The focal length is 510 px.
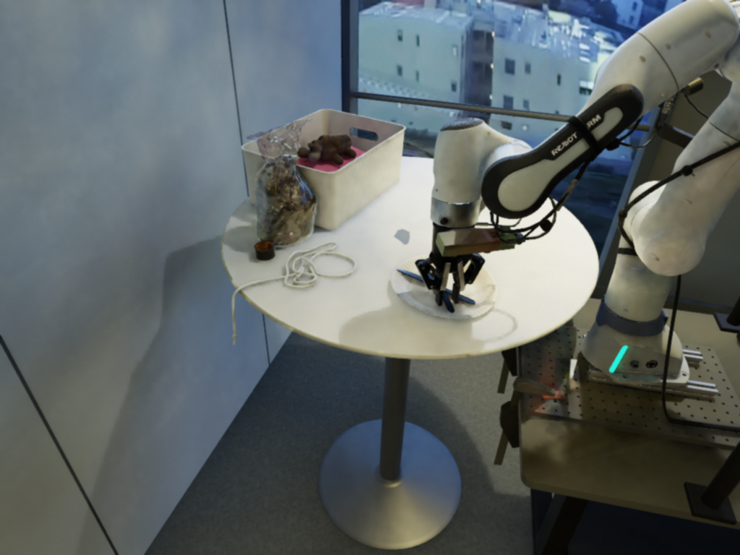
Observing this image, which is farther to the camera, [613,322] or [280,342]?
[280,342]

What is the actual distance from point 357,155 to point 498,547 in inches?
54.27

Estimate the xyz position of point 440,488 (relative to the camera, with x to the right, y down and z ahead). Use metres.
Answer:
(0.260, 0.778, 1.892)

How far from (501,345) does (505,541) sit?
44.78 inches

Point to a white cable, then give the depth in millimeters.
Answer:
[298, 276], 1098 millimeters

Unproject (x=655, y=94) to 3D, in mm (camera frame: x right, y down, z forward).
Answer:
(417, -267, 748)

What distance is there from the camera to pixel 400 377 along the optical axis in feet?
5.132

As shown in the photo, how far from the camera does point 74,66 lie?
1.060 meters

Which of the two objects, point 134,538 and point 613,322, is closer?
point 613,322

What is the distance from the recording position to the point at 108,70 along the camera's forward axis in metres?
1.148

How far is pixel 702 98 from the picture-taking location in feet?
7.372

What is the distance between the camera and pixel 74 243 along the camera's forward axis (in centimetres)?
115.1

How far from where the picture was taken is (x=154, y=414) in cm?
158.1

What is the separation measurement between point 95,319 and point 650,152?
2390 millimetres

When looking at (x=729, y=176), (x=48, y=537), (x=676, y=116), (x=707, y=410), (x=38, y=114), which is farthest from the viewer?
(x=676, y=116)

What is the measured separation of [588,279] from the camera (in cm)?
113.2

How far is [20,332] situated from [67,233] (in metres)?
0.230

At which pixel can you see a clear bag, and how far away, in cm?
[274, 186], 114.3 cm

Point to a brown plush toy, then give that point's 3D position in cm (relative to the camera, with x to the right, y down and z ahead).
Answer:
(325, 145), at (-11.8, -35.0, 135.9)

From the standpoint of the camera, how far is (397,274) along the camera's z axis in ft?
3.622
